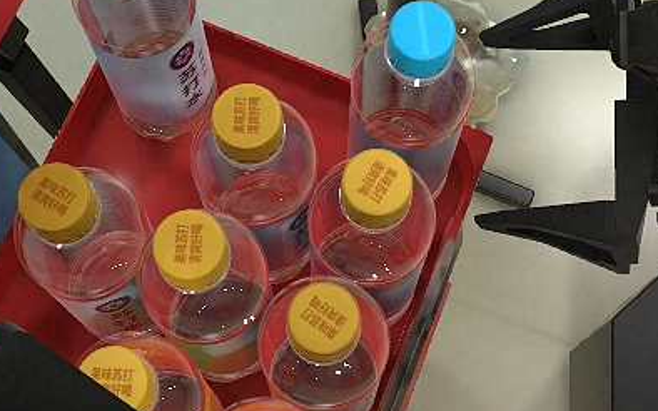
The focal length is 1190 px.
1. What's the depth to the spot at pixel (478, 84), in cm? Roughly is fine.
142 cm
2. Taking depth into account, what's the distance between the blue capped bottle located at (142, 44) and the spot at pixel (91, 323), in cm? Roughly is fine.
15 cm
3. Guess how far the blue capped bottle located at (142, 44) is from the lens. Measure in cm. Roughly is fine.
57 cm
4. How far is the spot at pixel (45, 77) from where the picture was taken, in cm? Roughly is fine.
77 cm
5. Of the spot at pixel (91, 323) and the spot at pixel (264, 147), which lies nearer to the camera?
The spot at pixel (264, 147)
